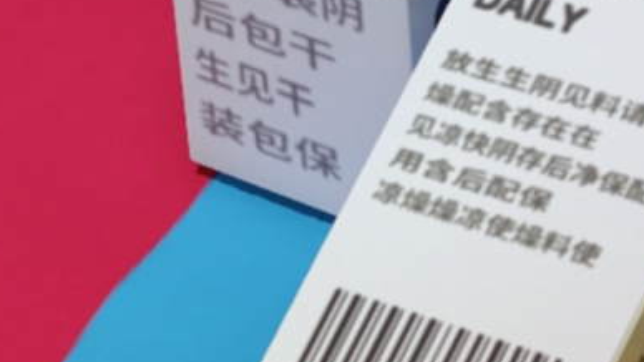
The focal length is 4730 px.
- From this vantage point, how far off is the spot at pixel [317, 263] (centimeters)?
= 54.2
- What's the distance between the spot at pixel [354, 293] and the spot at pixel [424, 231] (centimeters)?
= 1.1
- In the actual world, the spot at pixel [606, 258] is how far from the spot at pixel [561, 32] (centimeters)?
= 3.1
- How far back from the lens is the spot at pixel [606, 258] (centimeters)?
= 53.1
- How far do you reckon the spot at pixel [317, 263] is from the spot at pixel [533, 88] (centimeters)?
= 3.2
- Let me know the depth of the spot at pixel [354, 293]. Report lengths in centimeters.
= 53.8
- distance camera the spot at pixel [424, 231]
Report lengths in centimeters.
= 54.0
